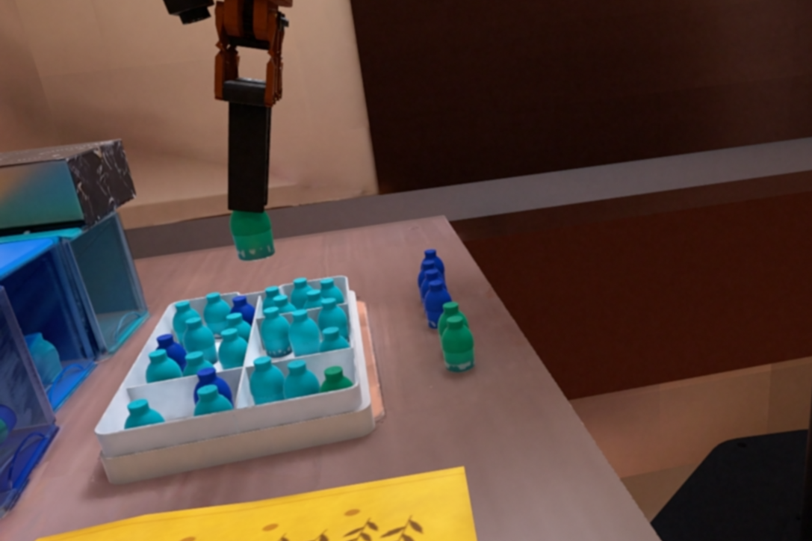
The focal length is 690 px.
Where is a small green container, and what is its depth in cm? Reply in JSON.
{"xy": [246, 228], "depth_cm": 43.8}
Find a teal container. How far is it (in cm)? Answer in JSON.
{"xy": [108, 266], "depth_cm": 66.2}
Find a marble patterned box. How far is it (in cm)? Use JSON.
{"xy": [47, 195], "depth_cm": 60.2}
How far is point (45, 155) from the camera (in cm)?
62.8
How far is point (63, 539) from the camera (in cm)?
28.6
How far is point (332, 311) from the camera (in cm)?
59.2
